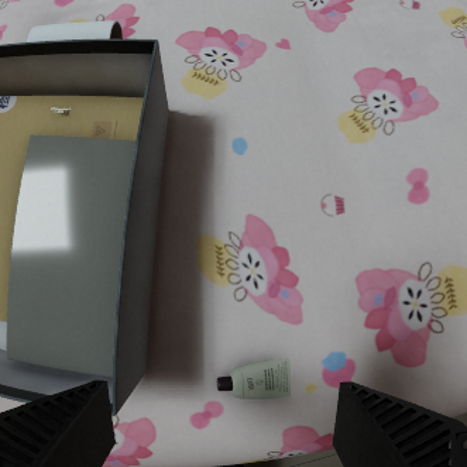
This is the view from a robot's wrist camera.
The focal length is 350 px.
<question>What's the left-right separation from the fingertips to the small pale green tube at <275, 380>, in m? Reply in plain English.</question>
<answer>Relative to the jaws, the side-to-side position of the small pale green tube at <275, 380> is 0.04 meters to the right.</answer>
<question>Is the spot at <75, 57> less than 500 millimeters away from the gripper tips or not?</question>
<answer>Yes.</answer>
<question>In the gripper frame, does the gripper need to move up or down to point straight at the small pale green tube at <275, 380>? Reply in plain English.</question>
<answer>In the gripper frame, the vertical direction toward the small pale green tube at <275, 380> is down.</answer>
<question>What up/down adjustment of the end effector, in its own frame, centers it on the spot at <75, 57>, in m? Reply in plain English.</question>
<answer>The up/down offset of the spot at <75, 57> from the tool axis, in the gripper frame, is 0.19 meters up.</answer>
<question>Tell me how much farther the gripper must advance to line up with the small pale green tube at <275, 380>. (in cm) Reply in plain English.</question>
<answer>Moving straight along its axis, the tool tip reaches the level of the small pale green tube at <275, 380> after 15 centimeters.</answer>
